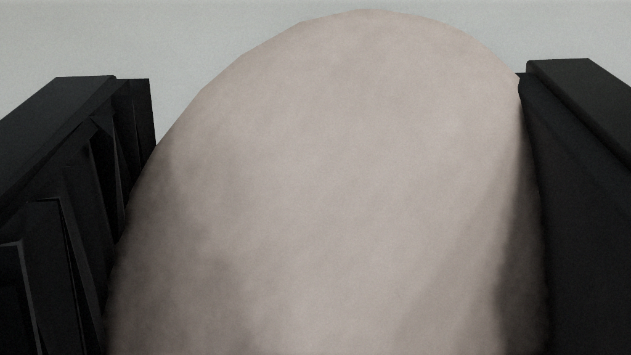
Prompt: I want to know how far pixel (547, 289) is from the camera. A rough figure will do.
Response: It's roughly 6 cm from the lens.

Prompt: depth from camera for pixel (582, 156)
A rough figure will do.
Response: Around 5 cm.

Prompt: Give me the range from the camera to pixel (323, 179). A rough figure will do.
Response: The depth is 6 cm.

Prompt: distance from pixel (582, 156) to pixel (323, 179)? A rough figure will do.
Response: About 2 cm.

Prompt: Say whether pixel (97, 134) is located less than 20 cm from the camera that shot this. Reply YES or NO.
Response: YES

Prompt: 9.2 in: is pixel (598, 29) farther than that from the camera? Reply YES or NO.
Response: NO

